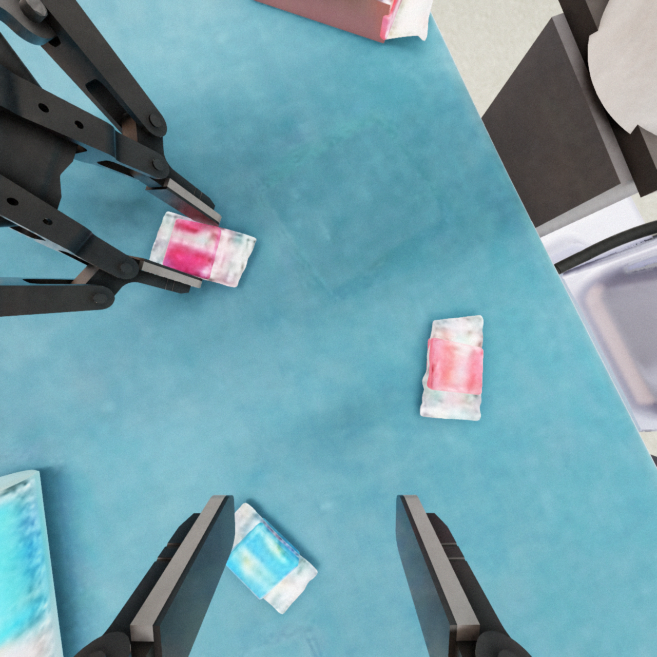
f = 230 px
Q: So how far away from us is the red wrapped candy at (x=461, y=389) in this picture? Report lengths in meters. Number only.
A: 0.153
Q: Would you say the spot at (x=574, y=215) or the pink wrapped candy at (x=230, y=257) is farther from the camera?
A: spot at (x=574, y=215)
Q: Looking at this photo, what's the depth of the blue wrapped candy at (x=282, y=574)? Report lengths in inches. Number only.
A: 5.9
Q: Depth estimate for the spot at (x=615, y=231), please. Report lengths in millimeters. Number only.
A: 525
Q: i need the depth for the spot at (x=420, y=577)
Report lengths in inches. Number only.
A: 2.6
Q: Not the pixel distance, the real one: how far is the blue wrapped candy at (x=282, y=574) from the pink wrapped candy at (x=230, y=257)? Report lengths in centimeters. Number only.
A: 21.9
